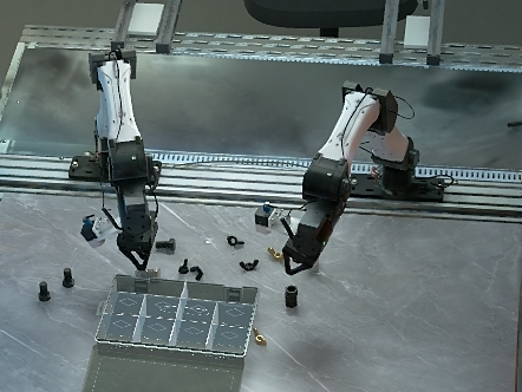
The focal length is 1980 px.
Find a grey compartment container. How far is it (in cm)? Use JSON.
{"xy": [202, 340], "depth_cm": 390.0}
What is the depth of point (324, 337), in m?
3.90
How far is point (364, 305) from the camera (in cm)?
396.0
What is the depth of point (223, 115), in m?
4.47
